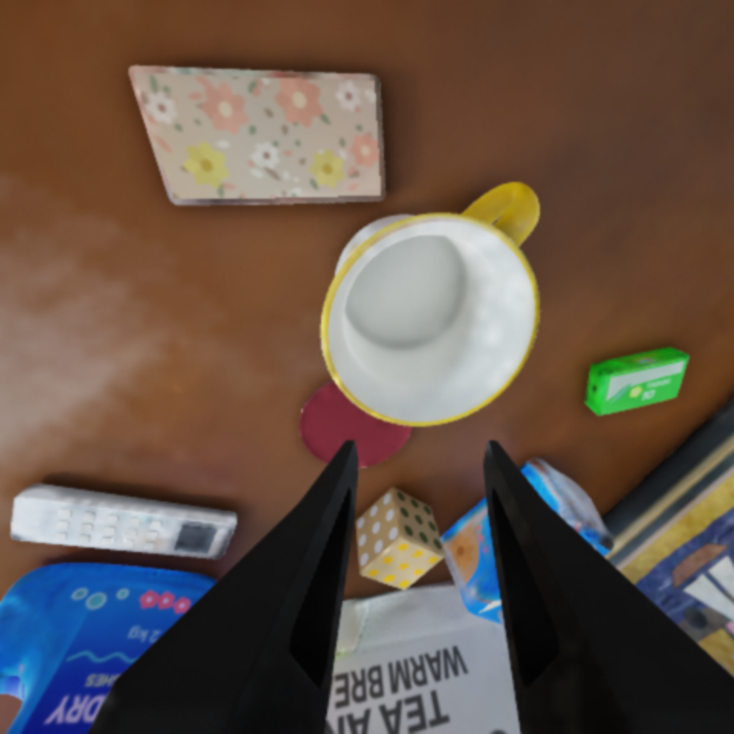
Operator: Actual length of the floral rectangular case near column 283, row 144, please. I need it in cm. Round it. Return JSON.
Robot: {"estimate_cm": 11}
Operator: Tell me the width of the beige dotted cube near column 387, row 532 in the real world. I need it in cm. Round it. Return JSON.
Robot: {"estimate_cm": 8}
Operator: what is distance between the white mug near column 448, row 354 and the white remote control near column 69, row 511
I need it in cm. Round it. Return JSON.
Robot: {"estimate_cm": 28}
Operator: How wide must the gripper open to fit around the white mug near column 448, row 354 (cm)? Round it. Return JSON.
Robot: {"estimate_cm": 10}
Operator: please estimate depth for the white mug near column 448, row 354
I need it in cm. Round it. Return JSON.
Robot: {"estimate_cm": 22}
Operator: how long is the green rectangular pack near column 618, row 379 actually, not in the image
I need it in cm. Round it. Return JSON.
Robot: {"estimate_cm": 8}
